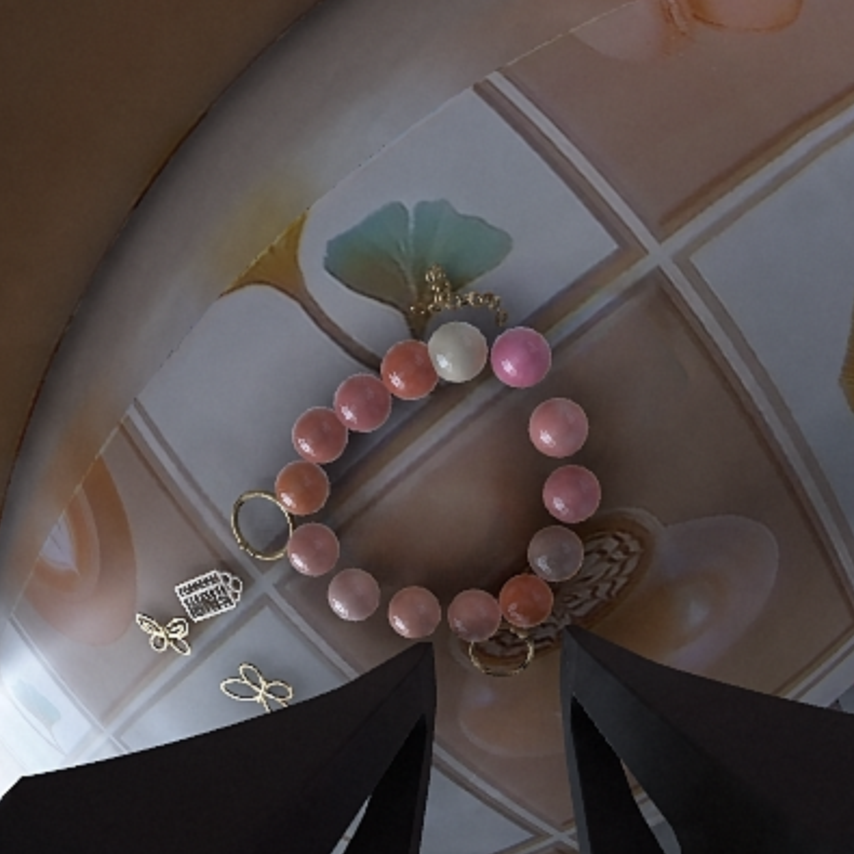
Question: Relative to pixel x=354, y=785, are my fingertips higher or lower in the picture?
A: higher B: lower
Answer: A

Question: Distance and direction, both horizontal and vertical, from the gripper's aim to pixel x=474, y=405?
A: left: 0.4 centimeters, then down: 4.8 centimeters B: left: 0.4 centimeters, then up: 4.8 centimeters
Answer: B

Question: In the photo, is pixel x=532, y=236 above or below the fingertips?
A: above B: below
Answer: A

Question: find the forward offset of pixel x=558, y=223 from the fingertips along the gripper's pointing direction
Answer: 0.6 centimeters

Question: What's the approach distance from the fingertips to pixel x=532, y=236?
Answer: 0.6 centimeters

